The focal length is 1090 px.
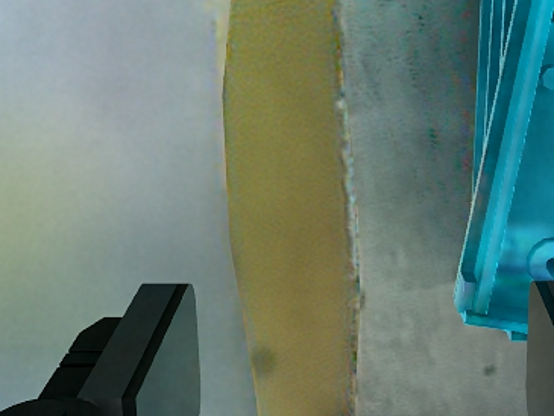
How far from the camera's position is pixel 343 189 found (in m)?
0.296

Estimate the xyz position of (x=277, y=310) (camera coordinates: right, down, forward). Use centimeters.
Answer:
(0.0, 2.9, 31.1)

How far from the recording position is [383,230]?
0.963ft

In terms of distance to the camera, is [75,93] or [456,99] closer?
[456,99]

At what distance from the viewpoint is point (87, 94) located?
0.314 meters

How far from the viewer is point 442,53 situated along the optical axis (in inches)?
11.08

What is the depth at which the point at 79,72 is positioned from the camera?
0.312 m

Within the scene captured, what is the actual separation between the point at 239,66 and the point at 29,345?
0.369ft

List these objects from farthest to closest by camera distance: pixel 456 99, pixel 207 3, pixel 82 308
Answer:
pixel 82 308, pixel 207 3, pixel 456 99

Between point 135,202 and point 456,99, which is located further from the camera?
point 135,202

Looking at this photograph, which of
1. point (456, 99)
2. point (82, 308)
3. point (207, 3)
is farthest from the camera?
point (82, 308)

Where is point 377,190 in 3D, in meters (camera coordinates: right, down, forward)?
(0.027, -0.005, 0.290)

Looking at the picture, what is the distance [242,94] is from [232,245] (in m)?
0.043

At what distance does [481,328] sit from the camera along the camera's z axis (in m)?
0.303

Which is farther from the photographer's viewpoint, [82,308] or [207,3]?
[82,308]

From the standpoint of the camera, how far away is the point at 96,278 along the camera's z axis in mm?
330

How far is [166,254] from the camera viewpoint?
0.327m

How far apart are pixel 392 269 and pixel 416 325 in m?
0.018

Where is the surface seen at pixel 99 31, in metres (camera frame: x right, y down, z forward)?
(-0.050, -0.050, 0.308)

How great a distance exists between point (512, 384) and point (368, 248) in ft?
0.195

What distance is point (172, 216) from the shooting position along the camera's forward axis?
323 millimetres

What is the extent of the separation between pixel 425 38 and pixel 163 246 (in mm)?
102

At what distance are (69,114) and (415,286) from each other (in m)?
0.110
